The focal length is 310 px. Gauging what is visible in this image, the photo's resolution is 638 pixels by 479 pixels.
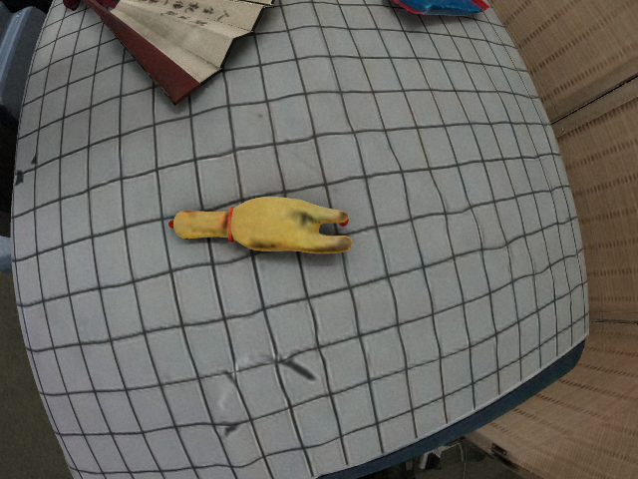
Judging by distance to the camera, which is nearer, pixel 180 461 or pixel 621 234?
pixel 180 461

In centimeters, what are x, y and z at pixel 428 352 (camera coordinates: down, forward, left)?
(10.9, 26.8, -10.5)

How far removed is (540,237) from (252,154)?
1.122ft

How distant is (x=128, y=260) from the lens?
23.2 centimetres

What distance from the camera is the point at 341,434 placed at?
0.804 feet

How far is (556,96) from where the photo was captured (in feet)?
1.452

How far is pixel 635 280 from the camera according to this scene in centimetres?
38.3

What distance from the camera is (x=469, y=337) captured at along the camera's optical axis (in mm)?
277

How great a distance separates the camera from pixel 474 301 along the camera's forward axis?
0.282 meters

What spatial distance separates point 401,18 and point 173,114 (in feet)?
0.994

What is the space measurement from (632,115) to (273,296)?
2.139 feet

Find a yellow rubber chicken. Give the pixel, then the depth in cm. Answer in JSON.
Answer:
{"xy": [276, 217], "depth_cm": 21.9}

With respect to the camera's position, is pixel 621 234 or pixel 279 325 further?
pixel 621 234

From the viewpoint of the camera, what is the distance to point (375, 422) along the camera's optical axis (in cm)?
25.2

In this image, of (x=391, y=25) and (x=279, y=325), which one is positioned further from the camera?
(x=391, y=25)

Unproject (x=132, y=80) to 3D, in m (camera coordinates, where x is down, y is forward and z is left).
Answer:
(-0.167, 0.248, 0.196)

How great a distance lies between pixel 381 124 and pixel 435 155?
6.5 centimetres

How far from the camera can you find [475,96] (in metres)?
0.316
